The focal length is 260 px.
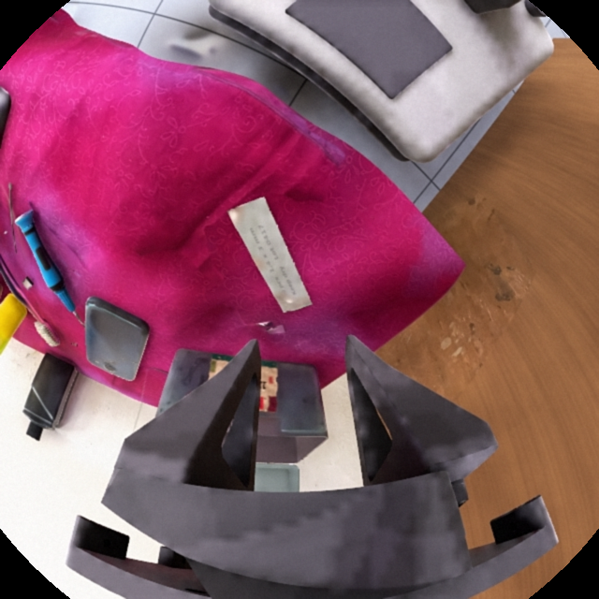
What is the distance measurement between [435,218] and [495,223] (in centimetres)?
18.2

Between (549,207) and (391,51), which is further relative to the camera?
(549,207)

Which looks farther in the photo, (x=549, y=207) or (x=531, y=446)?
(x=549, y=207)

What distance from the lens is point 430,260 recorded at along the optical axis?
0.553 feet

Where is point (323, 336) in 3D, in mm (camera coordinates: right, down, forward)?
(20, 31, 218)

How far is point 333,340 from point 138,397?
0.288 meters

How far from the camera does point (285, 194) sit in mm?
134

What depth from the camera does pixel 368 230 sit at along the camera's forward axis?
0.499 ft

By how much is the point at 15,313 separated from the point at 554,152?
84.1 cm

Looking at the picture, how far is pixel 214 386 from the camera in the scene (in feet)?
0.234

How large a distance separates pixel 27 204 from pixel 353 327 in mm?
287

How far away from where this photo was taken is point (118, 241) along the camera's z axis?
0.470 feet

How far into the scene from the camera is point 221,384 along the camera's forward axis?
73 millimetres

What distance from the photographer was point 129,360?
22.2 centimetres

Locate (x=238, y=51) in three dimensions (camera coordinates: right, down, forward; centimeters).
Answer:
(-12.2, -49.3, 33.6)

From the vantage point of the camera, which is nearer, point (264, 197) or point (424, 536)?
point (424, 536)

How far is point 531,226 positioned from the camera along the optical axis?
1.004 ft
